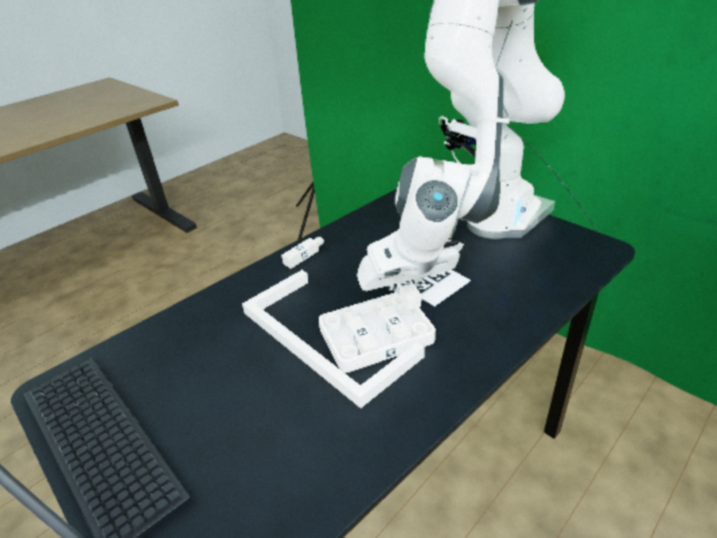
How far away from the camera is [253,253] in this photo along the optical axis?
2702mm

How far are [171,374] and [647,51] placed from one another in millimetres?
1477

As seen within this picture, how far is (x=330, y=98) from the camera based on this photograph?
2.29 metres

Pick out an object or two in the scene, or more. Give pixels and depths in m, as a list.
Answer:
- keyboard (121, 460): 0.852 m

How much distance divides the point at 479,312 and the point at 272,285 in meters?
0.49

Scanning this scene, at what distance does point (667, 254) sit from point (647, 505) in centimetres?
75.9

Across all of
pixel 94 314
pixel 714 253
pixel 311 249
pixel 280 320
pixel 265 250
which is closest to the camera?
pixel 280 320

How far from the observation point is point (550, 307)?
3.701ft

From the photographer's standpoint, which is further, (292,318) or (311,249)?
(311,249)

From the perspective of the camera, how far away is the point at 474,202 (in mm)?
888

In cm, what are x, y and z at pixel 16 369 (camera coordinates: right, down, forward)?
(-141.3, 41.4, 211.3)

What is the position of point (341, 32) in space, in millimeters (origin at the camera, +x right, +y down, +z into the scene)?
(-72, -962, 2093)

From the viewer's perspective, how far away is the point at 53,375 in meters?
1.05

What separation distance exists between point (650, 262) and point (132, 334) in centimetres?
156.7

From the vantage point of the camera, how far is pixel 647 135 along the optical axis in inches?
59.62

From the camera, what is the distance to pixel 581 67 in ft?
5.05

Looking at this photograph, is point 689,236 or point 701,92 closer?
point 701,92

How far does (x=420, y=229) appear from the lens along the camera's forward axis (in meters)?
0.83
